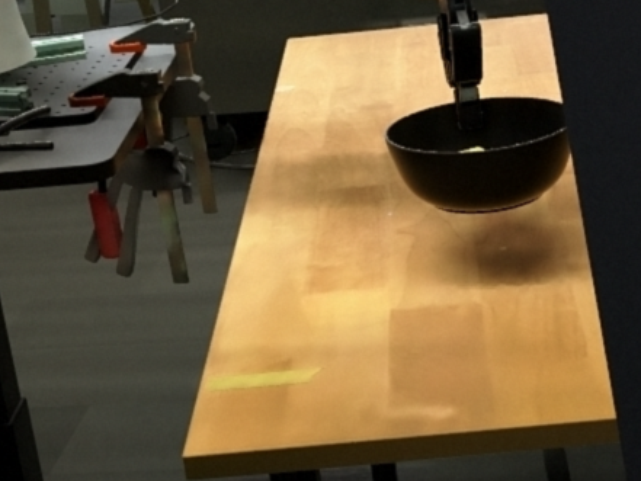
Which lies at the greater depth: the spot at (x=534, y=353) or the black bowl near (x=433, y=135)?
the black bowl near (x=433, y=135)
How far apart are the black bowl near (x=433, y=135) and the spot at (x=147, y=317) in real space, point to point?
about 6.1 ft
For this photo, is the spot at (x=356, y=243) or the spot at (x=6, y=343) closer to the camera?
the spot at (x=356, y=243)
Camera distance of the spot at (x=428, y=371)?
about 4.1 ft
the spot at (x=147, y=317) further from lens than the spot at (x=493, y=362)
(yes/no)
yes
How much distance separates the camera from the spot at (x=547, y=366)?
about 4.1 ft
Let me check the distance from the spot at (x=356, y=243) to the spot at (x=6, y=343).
about 2.3 ft
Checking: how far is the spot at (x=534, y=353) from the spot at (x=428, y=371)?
about 0.3 ft
